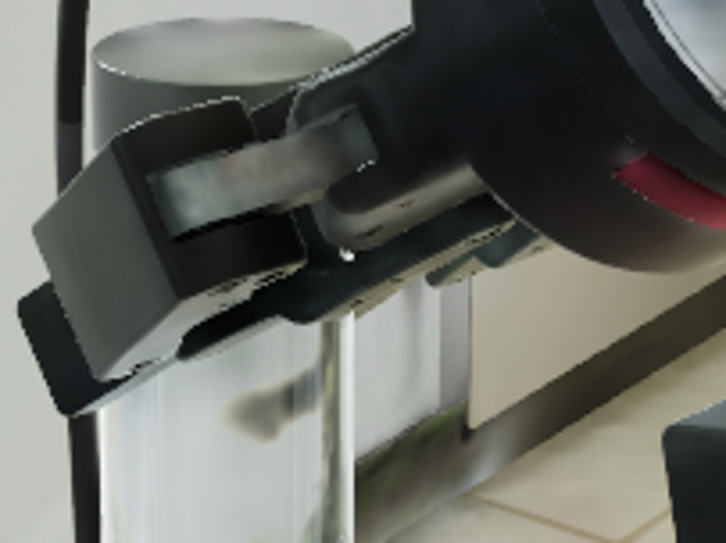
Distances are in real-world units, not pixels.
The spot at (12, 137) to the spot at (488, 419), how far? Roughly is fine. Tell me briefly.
approx 0.5 m
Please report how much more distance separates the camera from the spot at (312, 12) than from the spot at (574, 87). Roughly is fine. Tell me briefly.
My estimate is 1.6 m.
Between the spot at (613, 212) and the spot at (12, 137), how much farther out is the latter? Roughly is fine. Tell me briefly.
About 1.4 m further away.
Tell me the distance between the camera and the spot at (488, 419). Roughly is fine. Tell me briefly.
Roughly 2.5 m from the viewpoint.
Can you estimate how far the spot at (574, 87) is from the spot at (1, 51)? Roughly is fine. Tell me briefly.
Roughly 1.4 m in a straight line.
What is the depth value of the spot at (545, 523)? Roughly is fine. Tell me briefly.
Close to 2.5 m.
